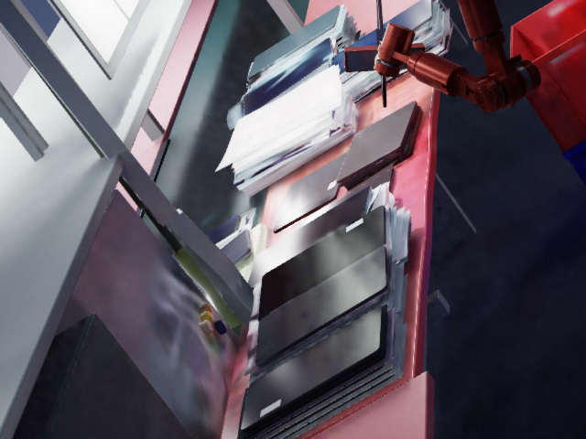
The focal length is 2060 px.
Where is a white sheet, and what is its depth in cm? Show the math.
Location: (301, 103)
Endpoints: (228, 145), (341, 82)
Size in the image = √((341 - 228)² + (145 - 82)²) = 129 px
Actual size ≈ 30.8 cm
Depth = focal length · actual size / size in the image = 2060 · 30.8 / 129 = 491.8 cm
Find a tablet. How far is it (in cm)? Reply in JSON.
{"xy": [298, 324], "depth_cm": 357.5}
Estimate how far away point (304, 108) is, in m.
4.63
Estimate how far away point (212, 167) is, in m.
5.28
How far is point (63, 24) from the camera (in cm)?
565.2
